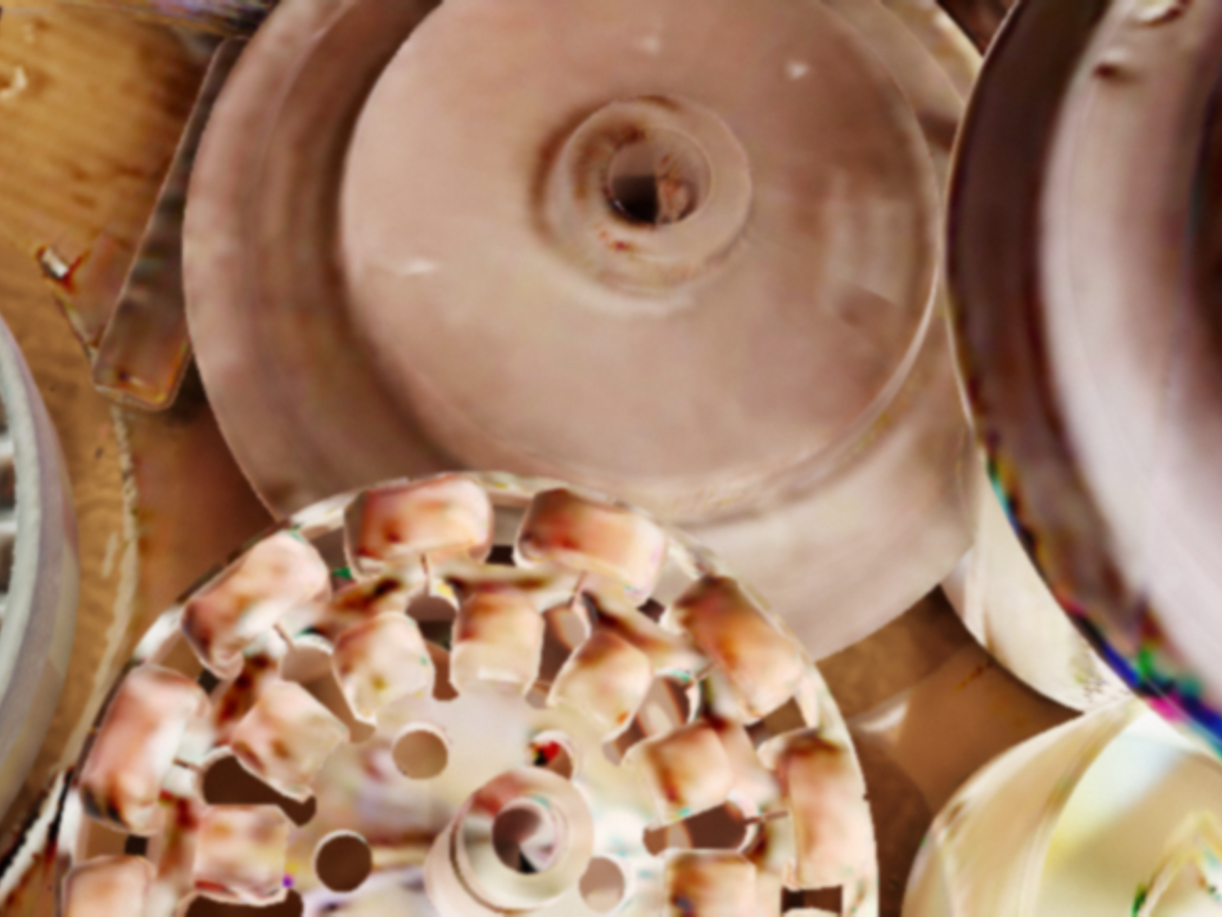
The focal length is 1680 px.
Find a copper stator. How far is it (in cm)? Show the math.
Position in the image: (580, 552)
Edge pixels: (108, 694), (829, 694)
Apparent span = 829 - 108 = 721 px
True span ≈ 10.9 cm
Distance from the camera = focal length × true span / apparent span = 1680 × 10.9 / 721 = 25.4 cm
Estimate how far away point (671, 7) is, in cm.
32.9
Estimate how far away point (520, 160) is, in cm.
31.7
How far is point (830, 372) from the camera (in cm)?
31.3
